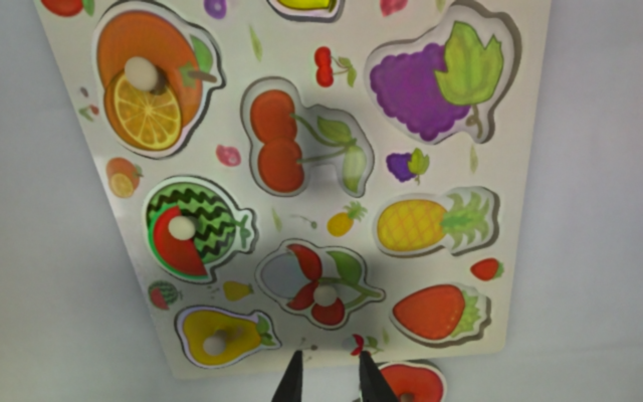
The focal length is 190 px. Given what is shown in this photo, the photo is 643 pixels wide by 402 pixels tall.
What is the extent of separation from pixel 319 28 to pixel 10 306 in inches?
9.90

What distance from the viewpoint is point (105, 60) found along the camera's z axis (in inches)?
3.41

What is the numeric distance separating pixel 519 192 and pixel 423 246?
0.184 feet

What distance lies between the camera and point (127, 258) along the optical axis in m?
0.116

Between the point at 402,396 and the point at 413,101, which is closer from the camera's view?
the point at 413,101

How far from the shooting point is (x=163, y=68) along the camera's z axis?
0.287ft

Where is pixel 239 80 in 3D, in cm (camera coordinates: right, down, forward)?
(-3.9, -5.6, 8.9)

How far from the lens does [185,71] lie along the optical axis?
88 millimetres

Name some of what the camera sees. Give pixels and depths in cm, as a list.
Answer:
- fruit puzzle board (387,130): 9.4 cm

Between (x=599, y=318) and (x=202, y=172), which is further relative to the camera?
(x=599, y=318)

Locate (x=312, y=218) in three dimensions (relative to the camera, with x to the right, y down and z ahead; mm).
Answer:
(-5, 10, 105)

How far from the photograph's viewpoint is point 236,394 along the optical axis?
0.464ft

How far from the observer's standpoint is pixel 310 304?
116 millimetres

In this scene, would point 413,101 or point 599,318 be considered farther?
point 599,318

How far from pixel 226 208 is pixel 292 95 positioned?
2.68 inches

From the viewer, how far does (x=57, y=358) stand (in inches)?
5.24

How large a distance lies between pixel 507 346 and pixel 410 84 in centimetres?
18.5

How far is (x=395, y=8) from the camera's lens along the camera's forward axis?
82mm
